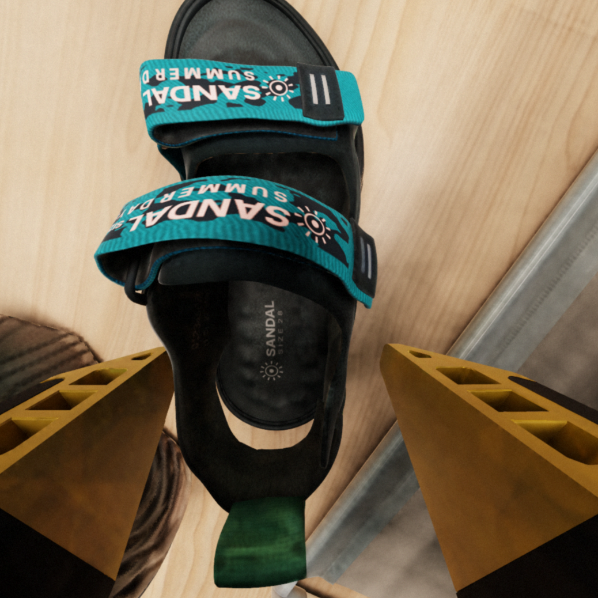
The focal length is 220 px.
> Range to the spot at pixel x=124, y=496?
Approx. 6.3 centimeters.
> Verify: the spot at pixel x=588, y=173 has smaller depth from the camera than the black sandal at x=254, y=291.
No.
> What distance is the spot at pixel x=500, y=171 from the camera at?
Approx. 13.2 centimeters.
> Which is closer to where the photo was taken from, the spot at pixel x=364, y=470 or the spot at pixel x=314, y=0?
The spot at pixel x=314, y=0.
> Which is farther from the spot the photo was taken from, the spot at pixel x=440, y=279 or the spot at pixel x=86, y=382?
The spot at pixel x=440, y=279.
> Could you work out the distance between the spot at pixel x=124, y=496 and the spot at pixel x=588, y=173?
Approx. 23.9 centimeters.
